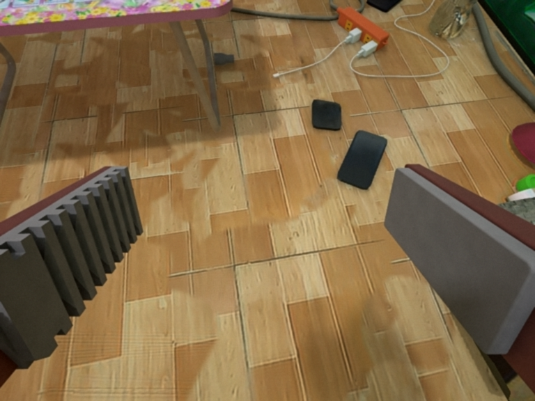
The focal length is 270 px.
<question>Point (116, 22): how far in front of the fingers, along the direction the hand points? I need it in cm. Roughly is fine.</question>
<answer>35 cm</answer>
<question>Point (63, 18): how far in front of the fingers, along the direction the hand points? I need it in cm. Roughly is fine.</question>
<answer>34 cm</answer>
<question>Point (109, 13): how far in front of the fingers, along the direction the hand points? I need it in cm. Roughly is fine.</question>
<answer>35 cm</answer>
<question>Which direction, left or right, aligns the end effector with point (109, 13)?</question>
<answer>Left</answer>
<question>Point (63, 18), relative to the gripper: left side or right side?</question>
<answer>Left</answer>
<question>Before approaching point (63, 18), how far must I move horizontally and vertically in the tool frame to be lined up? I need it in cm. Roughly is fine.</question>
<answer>25 cm left, 9 cm up</answer>
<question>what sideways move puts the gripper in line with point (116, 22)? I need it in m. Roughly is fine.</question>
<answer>0.19 m left</answer>
